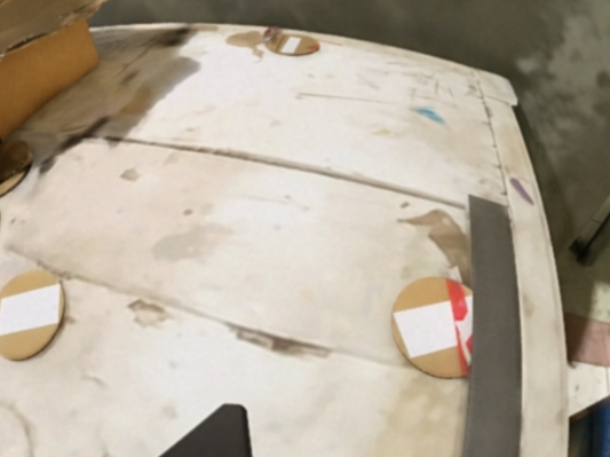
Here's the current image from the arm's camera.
> What is the lateral distance, with direction, from the gripper tips to the spot at [201, 215]? Give it in m.
0.041 left
> What's the sideways correction so the jaws line up with the open brown cardboard box at [32, 48]? Give it in m.
0.223 left
> How far do the arm's fingertips sit from the spot at [329, 254]? Give it in m. Number only.
0.133
> Still short of the spot at [201, 215] after the jaws advance 0.2 meters straight ahead?
No.
> The spot at [240, 56]: nearer than 0.4 meters to the end effector's fingertips?
Yes.
> In the wrist camera's image, what's the vertical gap between the open brown cardboard box at [32, 48] and the gripper's pointing direction? Give it in m.
0.164 up
